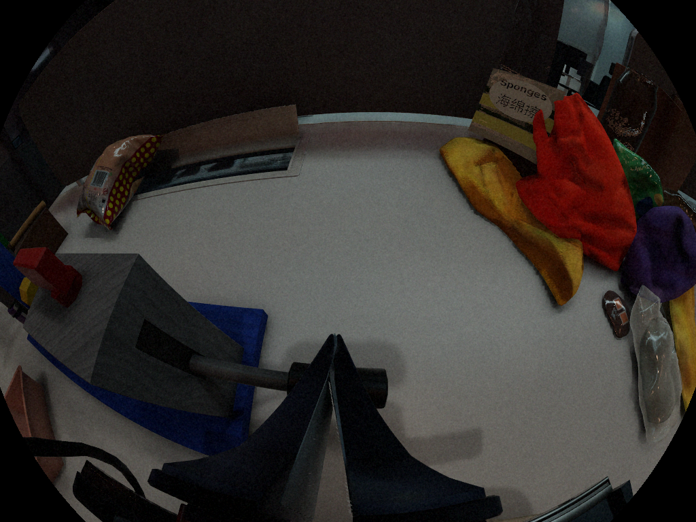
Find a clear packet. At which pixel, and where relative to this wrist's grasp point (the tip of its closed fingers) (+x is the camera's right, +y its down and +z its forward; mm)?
(631, 315), offset (291, 19, 33)

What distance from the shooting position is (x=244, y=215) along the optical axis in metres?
0.258

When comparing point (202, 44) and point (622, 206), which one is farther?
point (202, 44)

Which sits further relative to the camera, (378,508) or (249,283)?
(249,283)

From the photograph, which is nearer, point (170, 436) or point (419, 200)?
point (170, 436)

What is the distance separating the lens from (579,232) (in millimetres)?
179

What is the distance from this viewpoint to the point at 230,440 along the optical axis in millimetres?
121

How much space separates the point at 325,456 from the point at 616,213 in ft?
1.087

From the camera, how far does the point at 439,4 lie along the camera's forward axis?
0.202 metres

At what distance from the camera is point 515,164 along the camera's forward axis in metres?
0.250

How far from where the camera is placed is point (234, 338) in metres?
0.163

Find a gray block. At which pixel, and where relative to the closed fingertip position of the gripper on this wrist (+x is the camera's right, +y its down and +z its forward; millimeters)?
(85, 332), offset (-86, -11, -51)

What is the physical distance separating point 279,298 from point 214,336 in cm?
7.8

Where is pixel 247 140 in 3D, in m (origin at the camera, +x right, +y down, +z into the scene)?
(-0.160, -0.191, 0.352)

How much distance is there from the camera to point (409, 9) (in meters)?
0.215

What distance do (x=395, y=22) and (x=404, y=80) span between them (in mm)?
95

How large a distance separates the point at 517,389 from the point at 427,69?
40.6 centimetres

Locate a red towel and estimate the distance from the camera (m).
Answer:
(580, 192), 0.168 m

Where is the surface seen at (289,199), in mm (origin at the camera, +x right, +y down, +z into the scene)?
(-63, -67, 267)

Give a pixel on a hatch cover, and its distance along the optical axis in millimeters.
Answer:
(219,136), 342 millimeters

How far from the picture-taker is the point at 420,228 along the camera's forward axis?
23.4 centimetres
